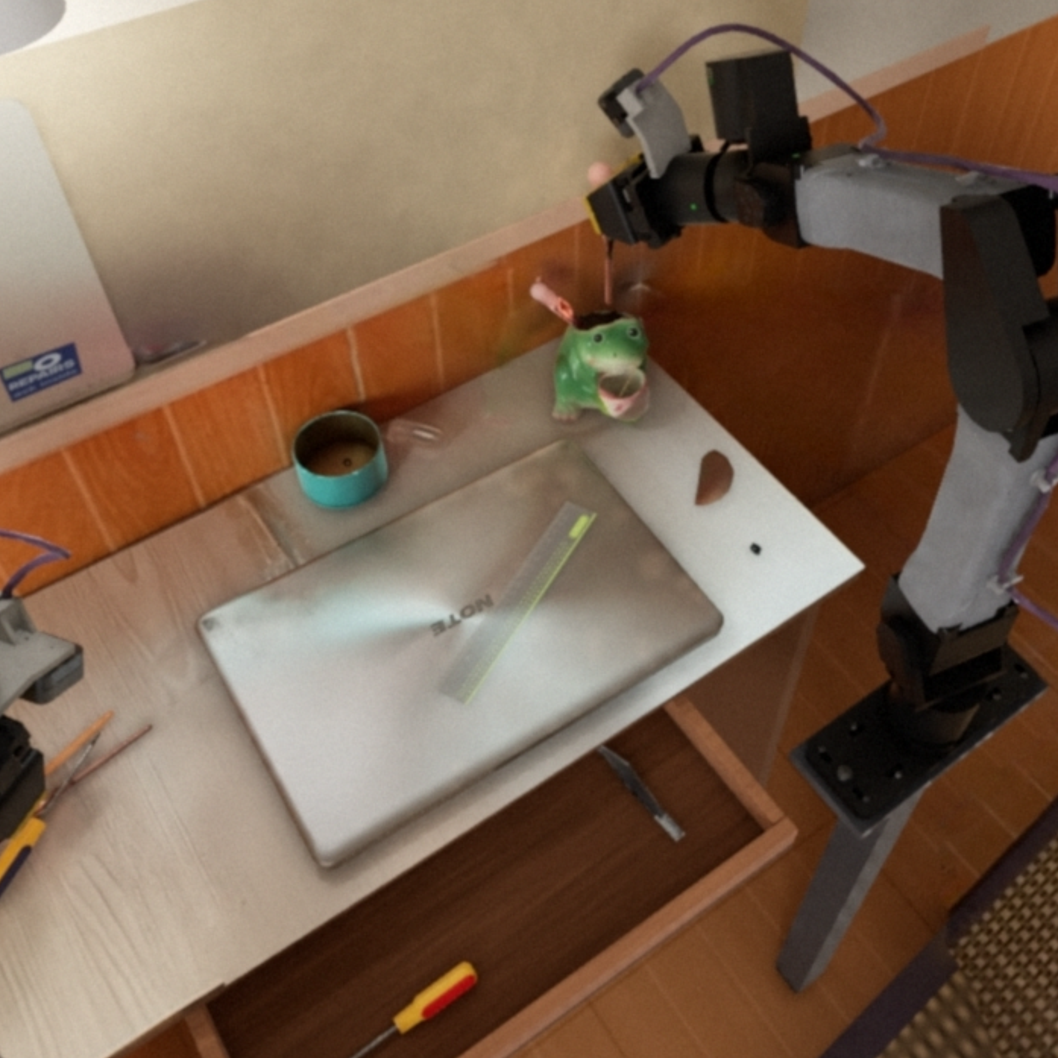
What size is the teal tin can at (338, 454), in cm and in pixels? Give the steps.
Real size ≈ 9.1 cm
Edges: (330, 412), (349, 508)
Size in pixels = sqrt((349 - 330)^2 + (508 - 412)^2) = 98 px
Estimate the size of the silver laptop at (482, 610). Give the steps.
Real size ≈ 36.1 cm
Edges: (256, 749), (638, 515)
Size in pixels = sqrt((638 - 256)^2 + (749 - 515)^2) = 448 px
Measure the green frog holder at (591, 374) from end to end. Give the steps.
Real size ≈ 9.8 cm
Edges: (600, 409), (603, 311)
Size in pixels = sqrt((603 - 600)^2 + (409 - 311)^2) = 98 px
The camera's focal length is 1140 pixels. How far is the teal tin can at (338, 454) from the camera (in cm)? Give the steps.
Depth = focal length * real size / size in pixels = 1140 * 9.1 / 98 = 105.9 cm
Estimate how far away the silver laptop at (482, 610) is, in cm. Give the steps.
Depth = focal length * real size / size in pixels = 1140 * 36.1 / 448 = 91.9 cm
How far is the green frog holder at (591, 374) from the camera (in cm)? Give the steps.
Depth = focal length * real size / size in pixels = 1140 * 9.8 / 98 = 114.0 cm
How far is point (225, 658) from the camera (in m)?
0.898
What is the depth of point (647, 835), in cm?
89.3
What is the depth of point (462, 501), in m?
1.007
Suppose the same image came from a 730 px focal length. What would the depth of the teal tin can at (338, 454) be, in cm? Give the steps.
Depth = focal length * real size / size in pixels = 730 * 9.1 / 98 = 67.8 cm
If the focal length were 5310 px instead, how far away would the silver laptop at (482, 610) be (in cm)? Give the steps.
Depth = focal length * real size / size in pixels = 5310 * 36.1 / 448 = 427.9 cm
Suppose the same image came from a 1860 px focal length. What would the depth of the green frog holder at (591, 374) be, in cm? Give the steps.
Depth = focal length * real size / size in pixels = 1860 * 9.8 / 98 = 186.0 cm
